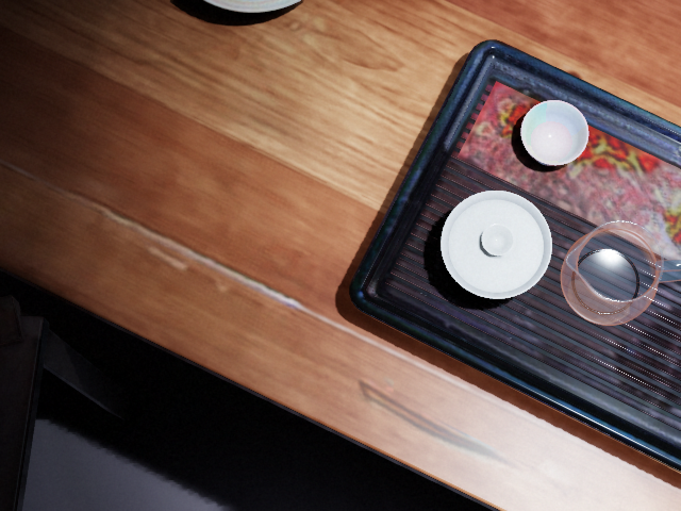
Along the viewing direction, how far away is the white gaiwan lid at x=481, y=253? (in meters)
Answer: ~1.24 metres.
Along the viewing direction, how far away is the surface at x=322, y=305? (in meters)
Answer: ~1.34 metres.
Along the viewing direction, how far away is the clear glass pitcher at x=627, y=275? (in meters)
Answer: ~1.29 metres.
